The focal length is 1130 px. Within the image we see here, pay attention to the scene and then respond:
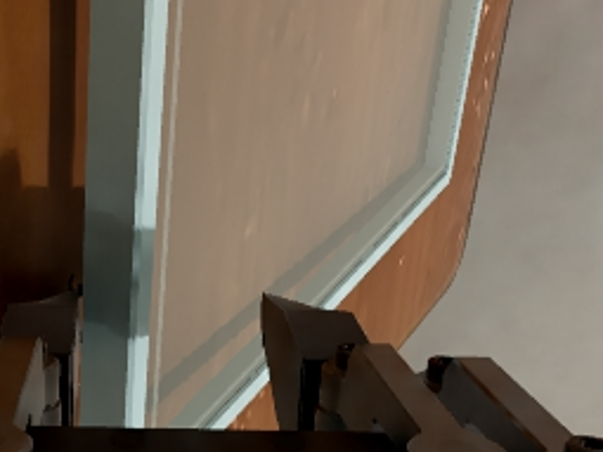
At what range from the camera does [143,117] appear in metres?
0.199

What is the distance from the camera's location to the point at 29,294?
21.8 centimetres

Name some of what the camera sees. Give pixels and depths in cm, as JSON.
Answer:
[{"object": "clear framed panel", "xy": [289, 84], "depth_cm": 26.1}]

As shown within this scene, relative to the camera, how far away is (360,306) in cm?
42.3

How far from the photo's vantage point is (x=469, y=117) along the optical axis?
486mm

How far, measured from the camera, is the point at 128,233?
209 millimetres

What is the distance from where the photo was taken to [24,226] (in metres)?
0.210

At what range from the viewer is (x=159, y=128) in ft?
0.671
